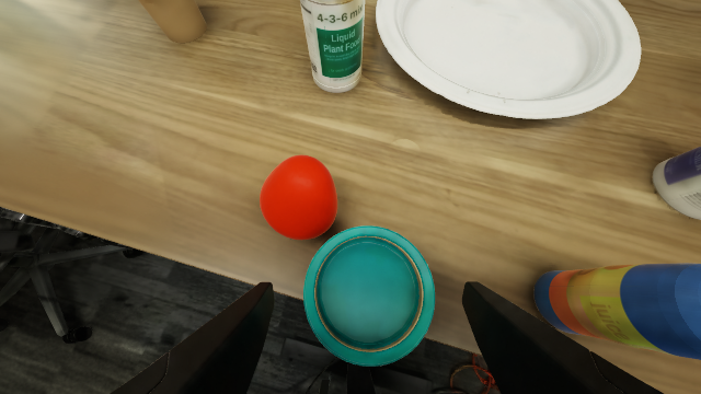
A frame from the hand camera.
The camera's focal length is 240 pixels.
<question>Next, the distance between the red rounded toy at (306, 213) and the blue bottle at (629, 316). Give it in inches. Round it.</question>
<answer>5 in</answer>
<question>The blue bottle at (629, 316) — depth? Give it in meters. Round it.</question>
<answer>0.09 m</answer>
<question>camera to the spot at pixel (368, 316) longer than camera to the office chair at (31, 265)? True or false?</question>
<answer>false</answer>
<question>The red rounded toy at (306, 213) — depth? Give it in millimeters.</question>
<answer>120 mm</answer>
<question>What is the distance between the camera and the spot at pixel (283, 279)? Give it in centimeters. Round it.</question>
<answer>14 cm</answer>
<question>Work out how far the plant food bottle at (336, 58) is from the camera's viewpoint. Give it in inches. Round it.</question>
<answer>7 in</answer>
